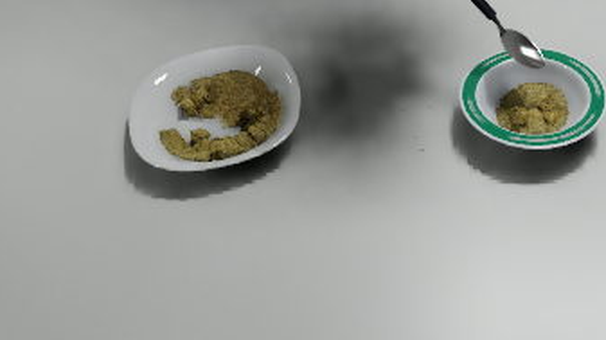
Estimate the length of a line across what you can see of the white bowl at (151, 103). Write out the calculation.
Actual size ≈ 21.3 cm
Opposite edges: (129, 129), (299, 87)
Apparent size = √((299 − 129)² + (129 − 87)²) = 175 px
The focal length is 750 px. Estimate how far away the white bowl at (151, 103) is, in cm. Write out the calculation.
Depth = focal length × actual size / apparent size = 750 × 21.3 / 175 = 91.3 cm
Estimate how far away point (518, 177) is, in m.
0.855
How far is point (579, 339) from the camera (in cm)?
71.8
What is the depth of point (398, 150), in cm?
90.1
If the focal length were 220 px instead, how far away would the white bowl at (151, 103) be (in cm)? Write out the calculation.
Depth = focal length × actual size / apparent size = 220 × 21.3 / 175 = 26.8 cm
